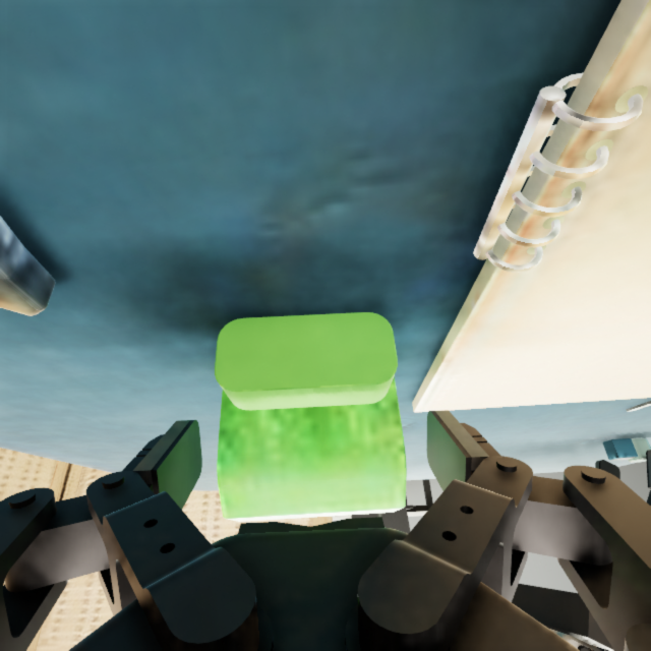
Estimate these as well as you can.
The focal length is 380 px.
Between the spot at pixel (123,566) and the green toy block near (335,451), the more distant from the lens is the green toy block near (335,451).
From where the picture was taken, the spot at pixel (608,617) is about 7.8 cm away.
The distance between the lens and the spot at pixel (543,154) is 7.5 cm.
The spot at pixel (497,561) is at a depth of 7.8 cm.
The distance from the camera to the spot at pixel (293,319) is 12.8 cm.
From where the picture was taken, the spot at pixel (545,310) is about 12.2 cm away.
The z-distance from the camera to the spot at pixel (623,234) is 9.0 cm.
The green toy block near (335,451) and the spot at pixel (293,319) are 4.6 cm apart.
